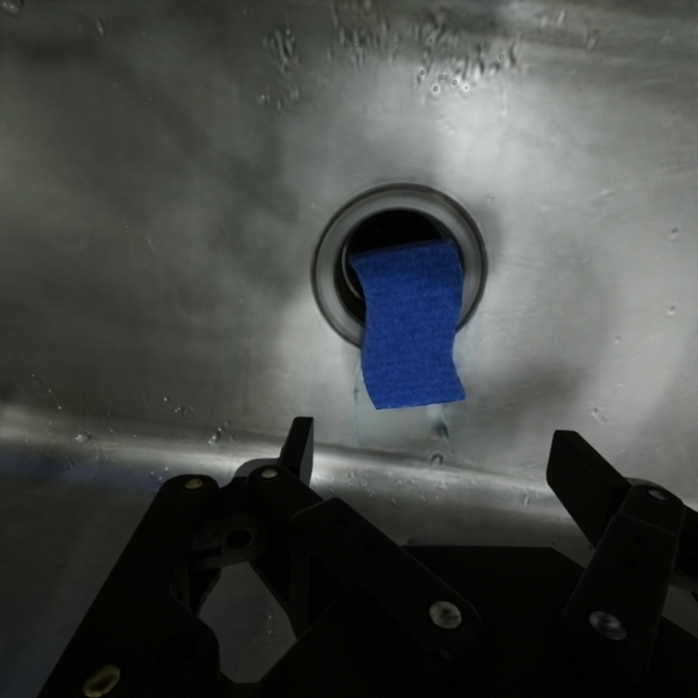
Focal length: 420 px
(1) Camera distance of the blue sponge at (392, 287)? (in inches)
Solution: ~10.9 in.
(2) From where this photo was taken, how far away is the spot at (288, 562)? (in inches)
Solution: ~4.3 in.
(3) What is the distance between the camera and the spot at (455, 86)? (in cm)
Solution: ~23.5 cm.
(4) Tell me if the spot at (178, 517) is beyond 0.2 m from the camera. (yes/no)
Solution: No.
